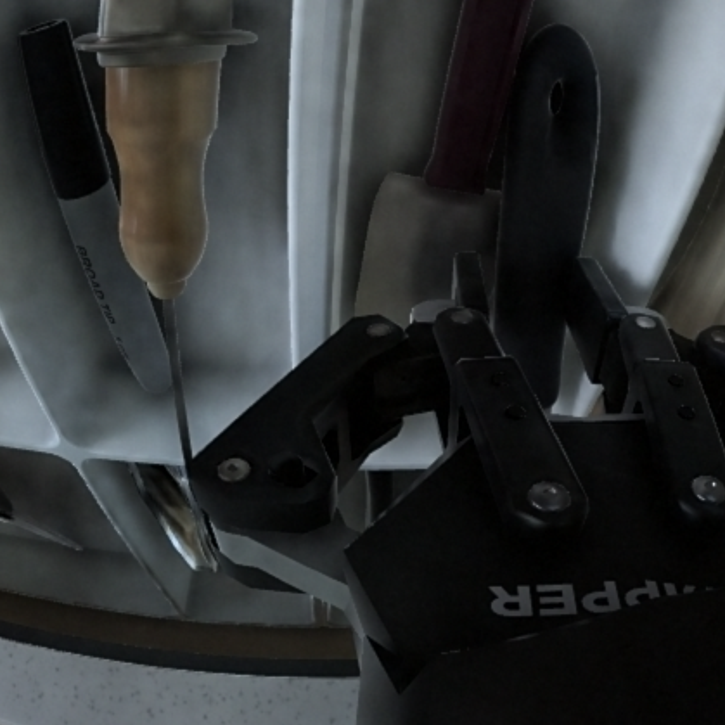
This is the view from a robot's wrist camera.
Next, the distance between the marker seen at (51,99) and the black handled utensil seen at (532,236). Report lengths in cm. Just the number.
14.0
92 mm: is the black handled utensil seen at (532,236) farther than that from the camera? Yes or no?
Yes
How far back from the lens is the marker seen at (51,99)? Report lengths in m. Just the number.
0.124
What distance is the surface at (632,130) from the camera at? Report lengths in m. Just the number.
0.140
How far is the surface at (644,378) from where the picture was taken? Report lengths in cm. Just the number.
9.6
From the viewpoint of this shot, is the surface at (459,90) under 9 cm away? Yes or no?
No
